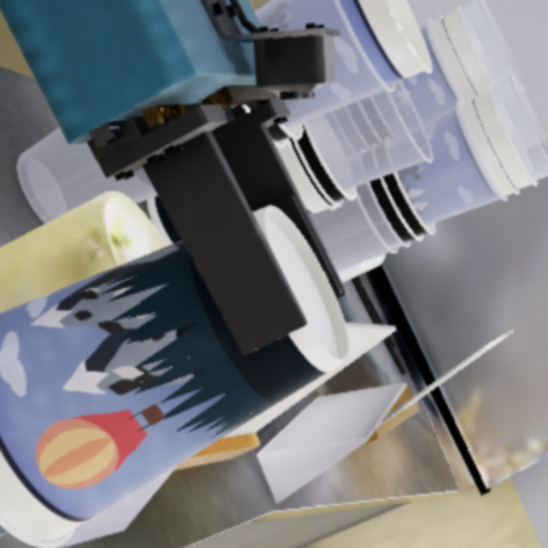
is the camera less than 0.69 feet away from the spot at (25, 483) no
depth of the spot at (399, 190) 3.9 feet
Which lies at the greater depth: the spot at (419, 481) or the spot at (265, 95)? the spot at (419, 481)
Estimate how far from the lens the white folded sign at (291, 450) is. 3.7 feet
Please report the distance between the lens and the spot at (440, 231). 5.7 feet
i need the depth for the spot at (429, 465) 5.3 feet
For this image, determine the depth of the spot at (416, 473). 5.1 feet
